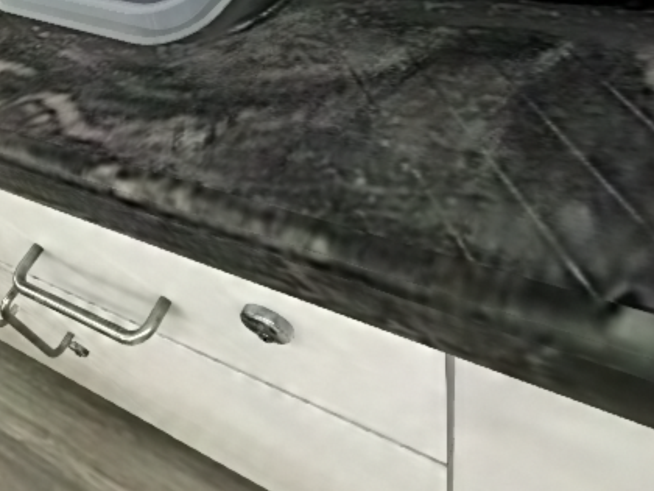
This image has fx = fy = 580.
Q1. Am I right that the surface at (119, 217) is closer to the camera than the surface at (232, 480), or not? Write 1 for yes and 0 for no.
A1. 1

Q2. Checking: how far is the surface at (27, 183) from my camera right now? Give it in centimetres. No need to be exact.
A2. roughly 23 centimetres

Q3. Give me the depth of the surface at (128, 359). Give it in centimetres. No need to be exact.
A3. roughly 55 centimetres

